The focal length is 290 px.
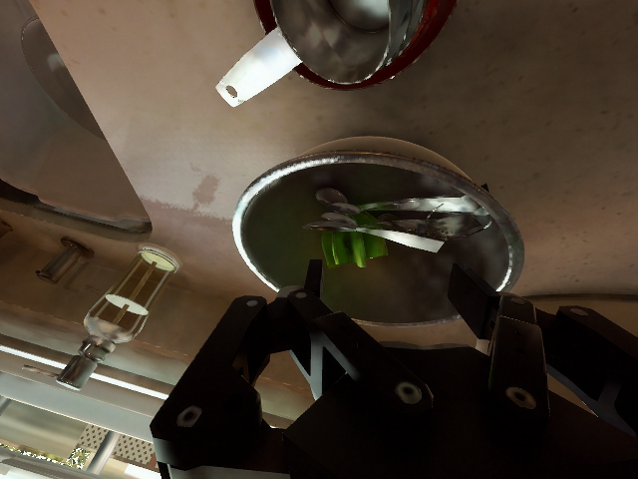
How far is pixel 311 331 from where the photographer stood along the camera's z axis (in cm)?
9.6

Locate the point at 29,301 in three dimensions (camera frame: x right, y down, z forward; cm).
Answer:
(-50.6, 10.9, 50.2)

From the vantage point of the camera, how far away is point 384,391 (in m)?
0.07

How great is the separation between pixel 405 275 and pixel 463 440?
0.23 meters

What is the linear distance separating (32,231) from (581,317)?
0.72 meters

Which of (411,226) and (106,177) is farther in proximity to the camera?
(106,177)

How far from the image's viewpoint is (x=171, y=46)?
0.643 ft

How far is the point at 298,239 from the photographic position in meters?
0.28

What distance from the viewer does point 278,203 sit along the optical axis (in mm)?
246

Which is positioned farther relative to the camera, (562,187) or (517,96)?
(562,187)

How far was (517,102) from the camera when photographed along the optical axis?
0.17 meters

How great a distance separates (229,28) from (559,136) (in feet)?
0.72

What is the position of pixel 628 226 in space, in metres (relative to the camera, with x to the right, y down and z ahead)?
(0.238, -0.010, 0.220)

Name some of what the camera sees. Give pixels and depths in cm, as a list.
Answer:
- glass soap dispenser (115,317): 36.9 cm
- small measuring cup (319,35): 13.6 cm
- metal utensil (442,204): 18.4 cm

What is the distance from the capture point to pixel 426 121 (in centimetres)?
19.5

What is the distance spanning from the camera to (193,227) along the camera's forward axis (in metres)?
0.37

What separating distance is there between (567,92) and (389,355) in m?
0.19

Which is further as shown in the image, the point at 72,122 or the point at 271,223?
the point at 72,122
